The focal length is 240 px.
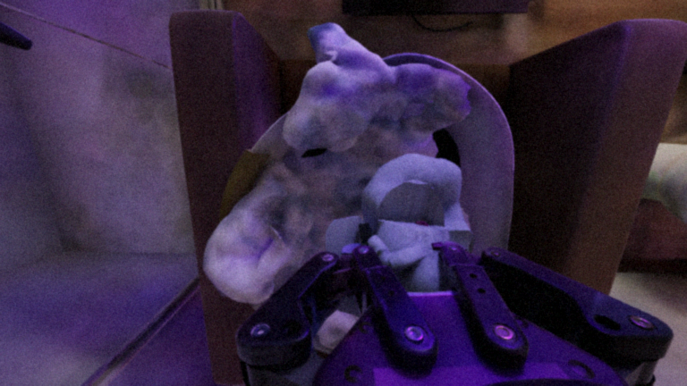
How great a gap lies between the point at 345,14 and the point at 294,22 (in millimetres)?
213

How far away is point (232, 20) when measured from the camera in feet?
1.143

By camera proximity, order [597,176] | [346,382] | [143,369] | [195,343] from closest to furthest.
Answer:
[346,382] < [597,176] < [143,369] < [195,343]

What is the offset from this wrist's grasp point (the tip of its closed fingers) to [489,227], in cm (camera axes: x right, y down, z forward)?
(16.6, 1.8, 16.1)

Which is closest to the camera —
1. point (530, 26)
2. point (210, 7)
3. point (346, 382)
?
point (346, 382)

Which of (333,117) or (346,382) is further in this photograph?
(333,117)

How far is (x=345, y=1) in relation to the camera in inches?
33.97

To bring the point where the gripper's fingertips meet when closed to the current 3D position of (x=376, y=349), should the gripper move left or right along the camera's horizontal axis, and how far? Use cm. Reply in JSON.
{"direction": "left", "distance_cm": 2.4}

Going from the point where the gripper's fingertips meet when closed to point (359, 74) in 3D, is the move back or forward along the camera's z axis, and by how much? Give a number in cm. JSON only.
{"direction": "forward", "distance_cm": 7.5}

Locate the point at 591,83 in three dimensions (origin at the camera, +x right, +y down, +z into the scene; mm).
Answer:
(399, -176, 391)

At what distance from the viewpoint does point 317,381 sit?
65 millimetres

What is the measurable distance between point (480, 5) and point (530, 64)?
1.681 ft

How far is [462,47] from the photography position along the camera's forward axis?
97.2 centimetres

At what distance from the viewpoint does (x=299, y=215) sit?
338 mm

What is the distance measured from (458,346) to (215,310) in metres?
0.507

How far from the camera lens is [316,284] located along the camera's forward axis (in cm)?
10.3

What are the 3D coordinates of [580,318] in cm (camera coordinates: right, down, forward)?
(7.8, 4.1, 8.0)

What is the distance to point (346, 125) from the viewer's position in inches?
10.35

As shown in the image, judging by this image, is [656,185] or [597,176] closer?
[597,176]

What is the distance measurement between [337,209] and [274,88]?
325 millimetres

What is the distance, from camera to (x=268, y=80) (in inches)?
19.60

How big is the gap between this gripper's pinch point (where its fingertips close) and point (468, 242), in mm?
55

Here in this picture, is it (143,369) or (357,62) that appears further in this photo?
(143,369)

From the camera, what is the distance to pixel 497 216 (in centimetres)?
31.0

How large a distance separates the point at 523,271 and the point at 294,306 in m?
0.097

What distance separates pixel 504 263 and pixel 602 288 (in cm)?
53.0

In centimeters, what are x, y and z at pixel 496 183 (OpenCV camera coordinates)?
(19.4, -1.2, 30.7)
